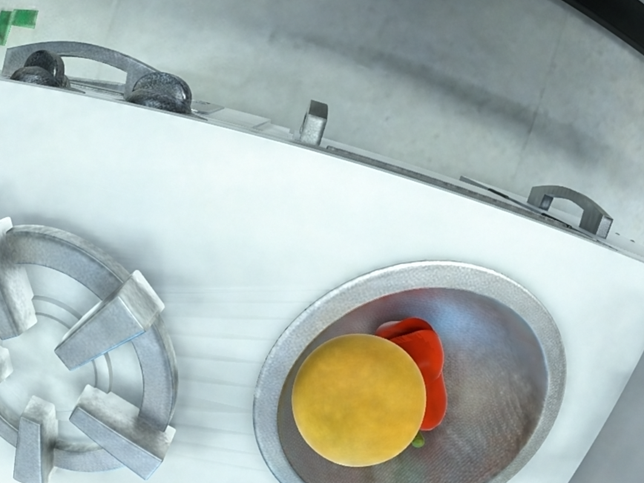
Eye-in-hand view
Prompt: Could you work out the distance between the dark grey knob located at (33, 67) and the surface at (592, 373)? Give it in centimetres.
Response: About 34.2 centimetres.

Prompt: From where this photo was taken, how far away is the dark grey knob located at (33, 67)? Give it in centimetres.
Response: About 20.7 centimetres.

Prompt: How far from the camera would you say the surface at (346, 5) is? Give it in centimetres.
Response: About 57.3 centimetres.

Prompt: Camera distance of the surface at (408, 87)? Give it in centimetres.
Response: About 60.7 centimetres.

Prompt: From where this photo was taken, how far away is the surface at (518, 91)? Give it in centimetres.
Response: About 61.4 centimetres.

